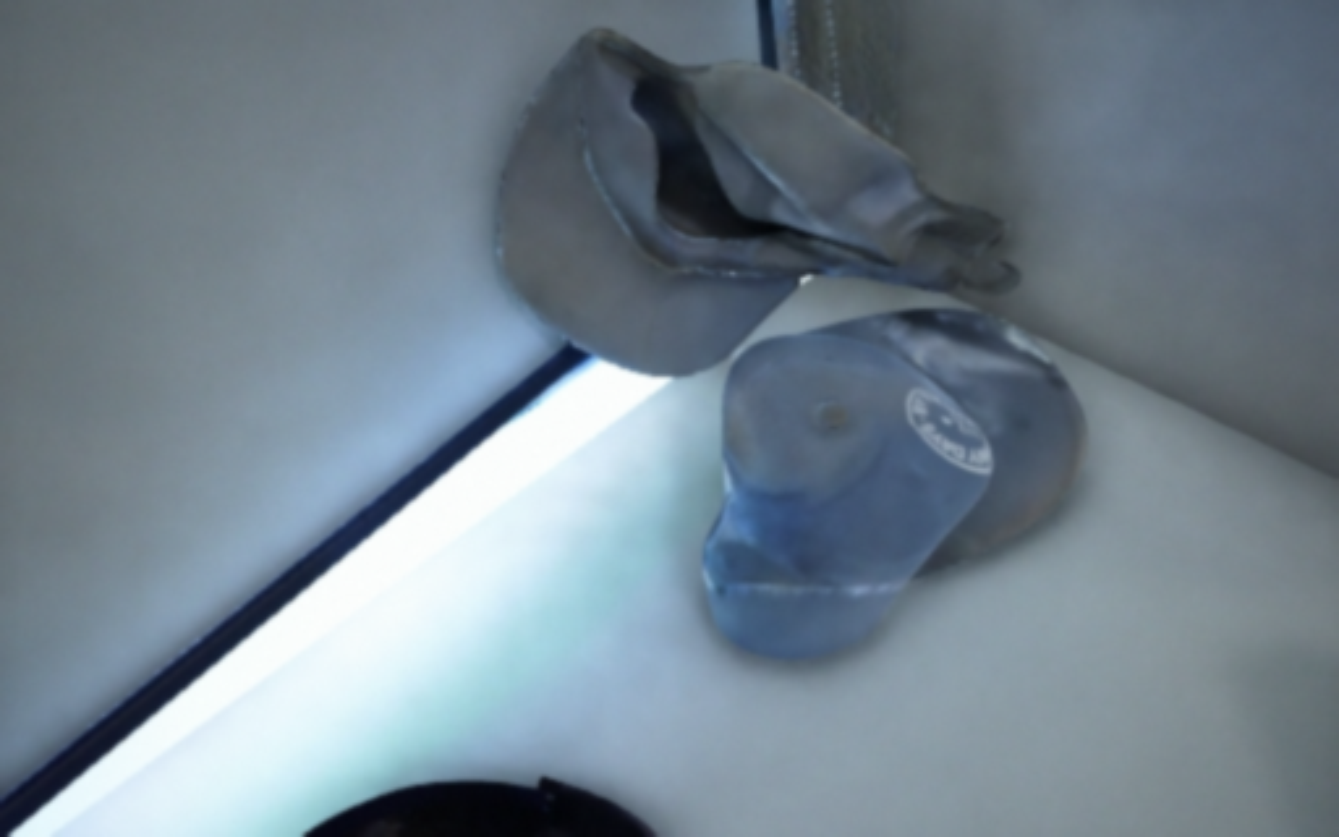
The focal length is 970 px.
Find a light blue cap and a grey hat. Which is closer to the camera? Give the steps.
Light blue cap: at (846, 516), depth ~ 42.2 cm
Grey hat: at (715, 197), depth ~ 53.4 cm
Depths: 42.2 < 53.4
Closer: light blue cap
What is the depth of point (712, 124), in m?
0.477
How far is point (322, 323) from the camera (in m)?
0.432
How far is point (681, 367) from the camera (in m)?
0.540
